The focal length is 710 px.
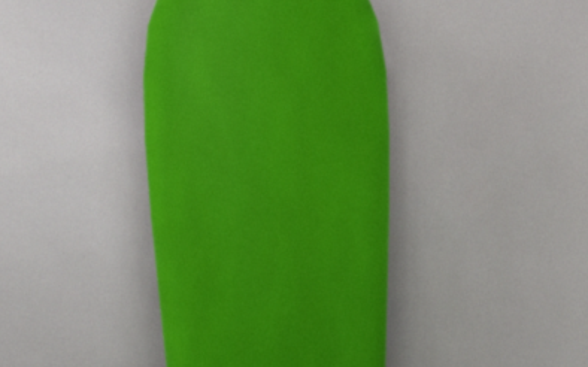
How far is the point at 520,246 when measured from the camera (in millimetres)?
94

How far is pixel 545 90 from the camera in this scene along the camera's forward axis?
0.10 metres

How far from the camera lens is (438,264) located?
0.309 feet

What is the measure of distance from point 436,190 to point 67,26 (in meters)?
0.05

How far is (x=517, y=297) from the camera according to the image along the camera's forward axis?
94 millimetres

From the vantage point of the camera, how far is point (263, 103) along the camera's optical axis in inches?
2.91

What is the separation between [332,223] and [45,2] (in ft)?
0.17

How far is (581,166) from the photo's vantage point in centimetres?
9.5

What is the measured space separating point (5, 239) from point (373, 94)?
0.05m

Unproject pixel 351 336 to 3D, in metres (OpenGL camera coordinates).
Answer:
(0.006, -0.016, -0.074)

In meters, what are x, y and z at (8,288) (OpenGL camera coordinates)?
(-0.037, -0.014, -0.094)

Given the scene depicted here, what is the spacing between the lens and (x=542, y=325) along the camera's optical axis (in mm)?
94

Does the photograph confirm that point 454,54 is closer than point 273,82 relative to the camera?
No

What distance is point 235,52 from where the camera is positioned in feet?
0.24

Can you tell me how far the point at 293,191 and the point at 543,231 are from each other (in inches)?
1.59

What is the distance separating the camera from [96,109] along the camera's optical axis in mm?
95

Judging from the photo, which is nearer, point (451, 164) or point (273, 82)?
point (273, 82)

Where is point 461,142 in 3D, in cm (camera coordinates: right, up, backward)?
(2.3, 0.6, -9.5)
